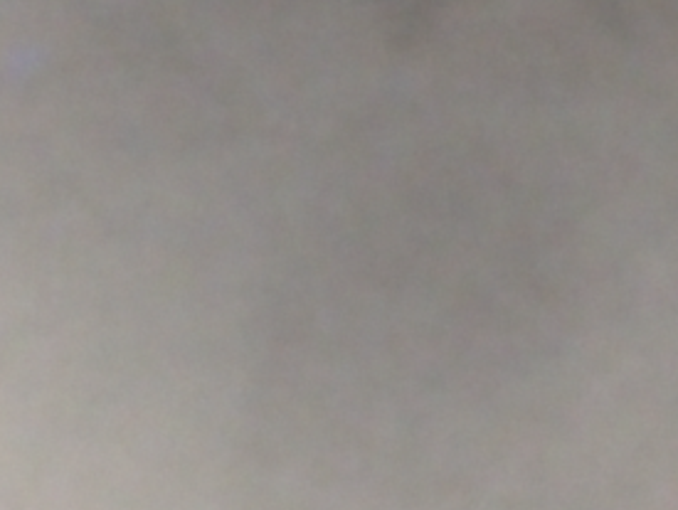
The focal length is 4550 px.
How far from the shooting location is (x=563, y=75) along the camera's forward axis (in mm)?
554

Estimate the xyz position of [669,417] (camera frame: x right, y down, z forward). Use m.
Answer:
(0.038, 0.019, 0.525)

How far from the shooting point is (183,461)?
52.5 centimetres

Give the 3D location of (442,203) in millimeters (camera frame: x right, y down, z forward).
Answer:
(12, -6, 544)

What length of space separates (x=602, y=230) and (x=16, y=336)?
71 mm

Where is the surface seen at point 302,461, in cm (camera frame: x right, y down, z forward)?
(-0.4, 2.4, 52.4)

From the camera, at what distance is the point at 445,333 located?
1.750 ft

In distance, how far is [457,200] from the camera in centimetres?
54.4

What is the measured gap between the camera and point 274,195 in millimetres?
546

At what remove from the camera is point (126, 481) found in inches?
20.63

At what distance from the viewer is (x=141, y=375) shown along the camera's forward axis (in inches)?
20.94

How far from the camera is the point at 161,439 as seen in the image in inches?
20.74

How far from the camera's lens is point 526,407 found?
0.527m
